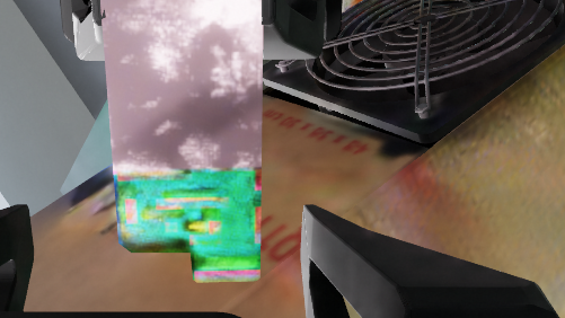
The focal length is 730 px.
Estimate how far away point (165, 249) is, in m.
0.204
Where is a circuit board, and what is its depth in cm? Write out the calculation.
Pixel: (156, 14)
Edge pixels: (109, 113), (261, 113)
Size in the image = 261 − 109 = 152 px
True size ≈ 3.9 cm
Distance = focal length × true size / size in the image = 730 × 3.9 / 152 = 18.7 cm
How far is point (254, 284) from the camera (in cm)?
29.1
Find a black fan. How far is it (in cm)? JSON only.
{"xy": [404, 60], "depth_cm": 36.4}
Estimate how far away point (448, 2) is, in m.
0.451
